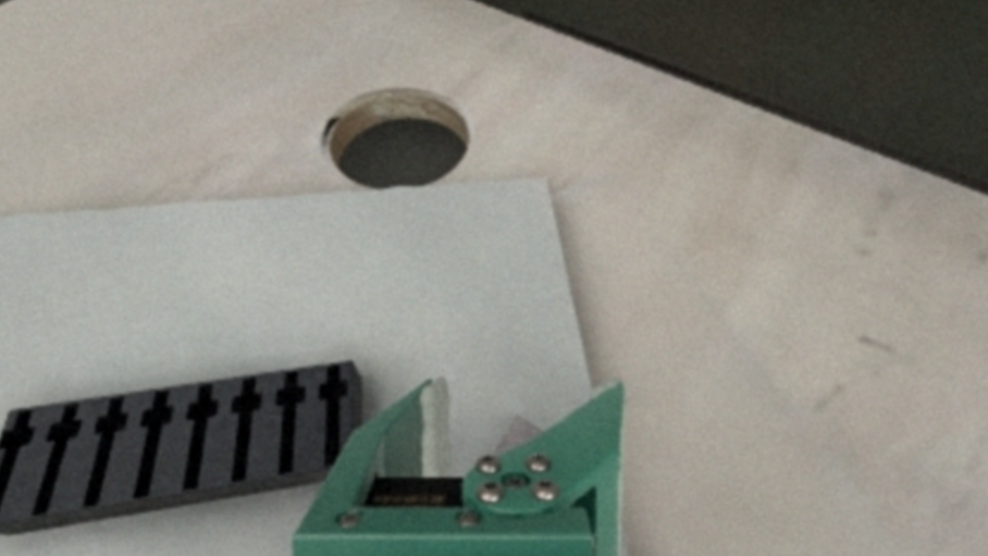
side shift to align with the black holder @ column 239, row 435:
9.0 cm to the left
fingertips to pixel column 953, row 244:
23.3 cm to the right, 5.1 cm up, 11.0 cm forward
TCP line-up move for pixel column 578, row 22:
5.1 cm to the right, 19.5 cm up
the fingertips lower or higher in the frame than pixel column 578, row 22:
lower
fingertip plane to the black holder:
1.3 cm
